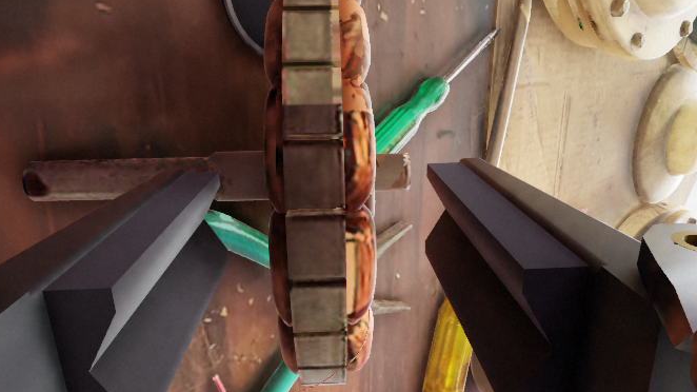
Between the green screwdriver near x=404, y=124 and the cream disc near x=681, y=109, the lens is nearest to the green screwdriver.
The estimated depth of the motor core near x=305, y=13 from the camera is 9.7cm.
From the lens, the surface at x=118, y=100 is about 16.6cm away.
Between the surface at x=309, y=143 and the surface at x=123, y=139, the one that comes first in depth is the surface at x=309, y=143.
From where the picture was taken, the surface at x=351, y=334 is about 10.9cm away.
The actual distance between the green screwdriver near x=404, y=124 and the motor core near x=305, y=13 is close to 14.0cm.
Given the surface at x=135, y=302 and the surface at x=212, y=209, the farther one from the lens is the surface at x=212, y=209.
